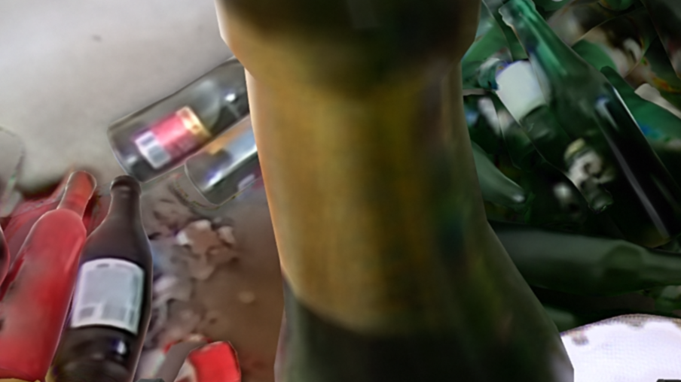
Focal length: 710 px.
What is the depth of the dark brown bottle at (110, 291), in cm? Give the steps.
True size ≈ 6.7 cm
Opposite edges: (75, 282), (151, 303)
Size in pixels = √((151 - 75)² + (303 - 282)²) = 79 px
Depth = focal length × true size / size in pixels = 710 × 6.7 / 79 = 60.2 cm
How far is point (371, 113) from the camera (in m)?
0.077
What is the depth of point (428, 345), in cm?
10.3
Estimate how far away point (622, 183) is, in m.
0.633
